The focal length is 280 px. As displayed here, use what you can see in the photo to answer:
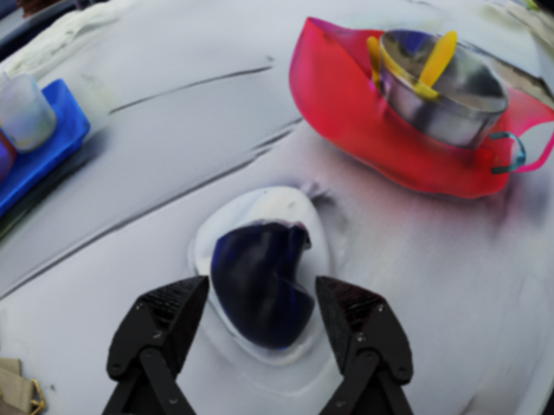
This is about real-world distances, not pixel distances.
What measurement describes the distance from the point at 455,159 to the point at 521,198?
17.0cm

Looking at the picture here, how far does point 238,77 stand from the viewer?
0.36m

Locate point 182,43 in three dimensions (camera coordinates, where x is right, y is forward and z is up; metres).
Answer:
(-0.172, 0.429, 0.301)

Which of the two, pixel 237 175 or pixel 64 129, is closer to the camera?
pixel 237 175

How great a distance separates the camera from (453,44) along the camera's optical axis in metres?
0.18

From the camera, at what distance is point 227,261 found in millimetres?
183

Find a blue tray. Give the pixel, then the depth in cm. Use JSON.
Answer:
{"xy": [32, 167], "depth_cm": 27.6}

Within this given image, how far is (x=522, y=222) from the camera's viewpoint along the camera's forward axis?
25.1 centimetres

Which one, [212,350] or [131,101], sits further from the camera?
[131,101]

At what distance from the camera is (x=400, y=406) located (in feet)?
0.23

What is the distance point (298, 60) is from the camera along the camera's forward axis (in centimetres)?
23.2

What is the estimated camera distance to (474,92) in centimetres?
24.9

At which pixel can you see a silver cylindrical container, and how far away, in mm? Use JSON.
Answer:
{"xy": [451, 118], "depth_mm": 188}

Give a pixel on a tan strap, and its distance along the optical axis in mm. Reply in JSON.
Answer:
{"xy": [21, 388], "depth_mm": 140}

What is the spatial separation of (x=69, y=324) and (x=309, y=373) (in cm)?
21.2

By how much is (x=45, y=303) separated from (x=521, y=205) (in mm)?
552

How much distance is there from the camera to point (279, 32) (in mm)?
447

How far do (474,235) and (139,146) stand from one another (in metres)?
0.39

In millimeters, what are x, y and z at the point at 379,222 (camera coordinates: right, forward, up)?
(96, 251, -15)

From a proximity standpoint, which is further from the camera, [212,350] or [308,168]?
[308,168]
